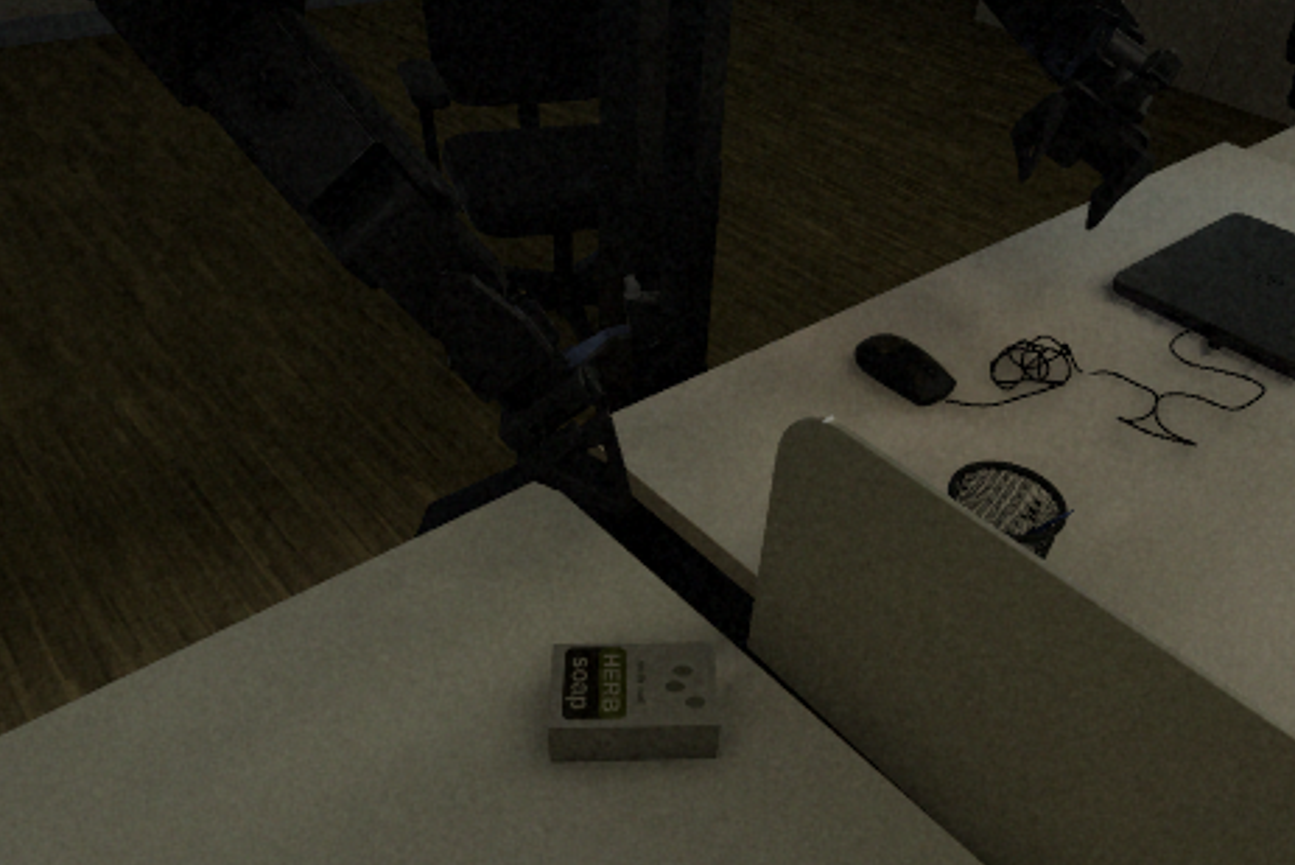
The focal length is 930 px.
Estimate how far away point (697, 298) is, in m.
1.285
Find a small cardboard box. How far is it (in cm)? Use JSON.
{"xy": [619, 718], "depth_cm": 62.7}
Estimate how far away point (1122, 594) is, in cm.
76.1
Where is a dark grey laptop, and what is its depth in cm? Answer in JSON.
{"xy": [1257, 306], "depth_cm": 110.6}
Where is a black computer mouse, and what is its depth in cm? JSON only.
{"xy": [896, 354], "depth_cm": 94.2}
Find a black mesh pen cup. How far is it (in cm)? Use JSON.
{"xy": [1033, 513], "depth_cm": 72.8}
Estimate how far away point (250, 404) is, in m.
2.160
